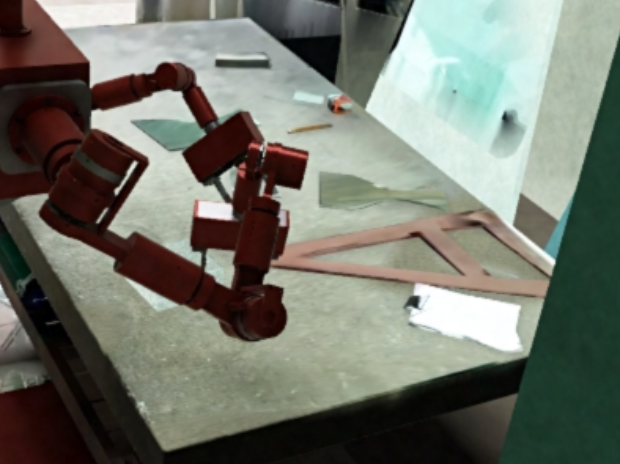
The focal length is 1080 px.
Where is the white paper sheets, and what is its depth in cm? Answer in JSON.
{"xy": [476, 327], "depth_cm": 222.4}
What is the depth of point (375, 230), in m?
2.509
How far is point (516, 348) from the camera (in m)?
2.181
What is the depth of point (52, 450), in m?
2.332
